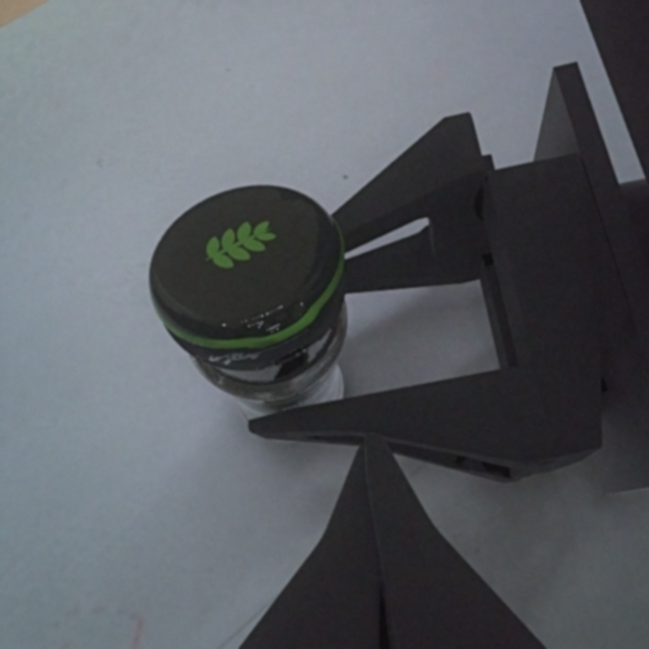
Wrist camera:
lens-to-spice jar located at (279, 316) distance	10.1 cm
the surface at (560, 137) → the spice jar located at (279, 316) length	9.6 cm
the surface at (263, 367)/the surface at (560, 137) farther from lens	the surface at (560, 137)
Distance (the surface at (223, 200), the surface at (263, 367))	3.7 cm
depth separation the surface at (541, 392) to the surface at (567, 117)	2.1 cm
